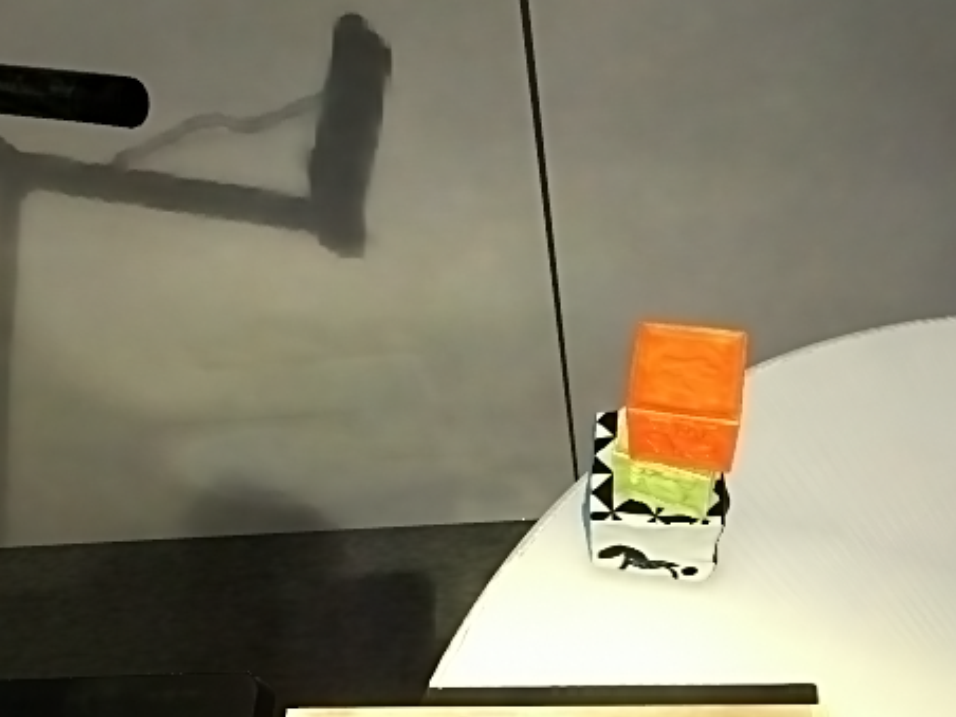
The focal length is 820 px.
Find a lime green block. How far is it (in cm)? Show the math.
Position in the image: (637, 483)
Endpoints: (611, 450), (714, 485)
Apparent span = √((714 − 611)² + (485 − 450)²) = 109 px
True span ≈ 5.7 cm
Distance from the camera = focal length × true span ÷ apparent span = 820 × 5.7 ÷ 109 = 42.9 cm
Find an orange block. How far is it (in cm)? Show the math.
Position in the image: (673, 373)
Endpoints: (676, 466), (694, 326)
Apparent span = √((694 − 676)² + (466 − 326)²) = 141 px
True span ≈ 7.5 cm
Distance from the camera = focal length × true span ÷ apparent span = 820 × 7.5 ÷ 141 = 43.6 cm
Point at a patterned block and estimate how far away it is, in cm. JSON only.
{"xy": [641, 529], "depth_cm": 48.2}
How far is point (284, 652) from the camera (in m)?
1.615
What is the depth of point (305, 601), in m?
1.667
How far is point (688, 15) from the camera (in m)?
0.737
